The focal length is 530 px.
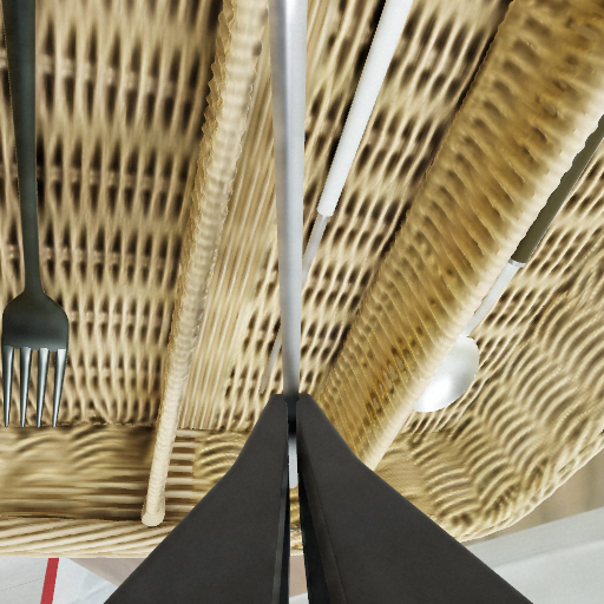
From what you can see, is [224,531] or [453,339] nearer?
[224,531]

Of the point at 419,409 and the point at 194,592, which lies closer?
the point at 194,592

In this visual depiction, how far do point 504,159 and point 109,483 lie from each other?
0.694 feet

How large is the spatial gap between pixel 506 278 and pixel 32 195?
0.608 feet

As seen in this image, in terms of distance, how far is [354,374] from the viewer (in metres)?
0.240

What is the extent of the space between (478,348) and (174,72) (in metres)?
0.195

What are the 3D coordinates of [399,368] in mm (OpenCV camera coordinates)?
(38, 26, 204)

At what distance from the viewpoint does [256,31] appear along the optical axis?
0.341 feet

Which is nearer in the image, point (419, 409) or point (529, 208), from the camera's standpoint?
point (529, 208)

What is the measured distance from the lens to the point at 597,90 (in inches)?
4.96

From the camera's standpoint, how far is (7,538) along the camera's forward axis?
208mm

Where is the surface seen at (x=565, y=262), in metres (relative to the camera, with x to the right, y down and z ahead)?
(0.119, -0.018, 0.238)

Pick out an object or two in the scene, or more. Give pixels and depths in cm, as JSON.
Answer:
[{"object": "white-handled chopstick", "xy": [293, 94], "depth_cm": 6.5}, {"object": "dark metal fork", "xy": [35, 326], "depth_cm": 21.1}]

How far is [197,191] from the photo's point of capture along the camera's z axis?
175mm

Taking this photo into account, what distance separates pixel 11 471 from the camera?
233 millimetres

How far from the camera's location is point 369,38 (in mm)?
164

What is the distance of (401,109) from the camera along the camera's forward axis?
182 millimetres

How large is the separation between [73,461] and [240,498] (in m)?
0.206
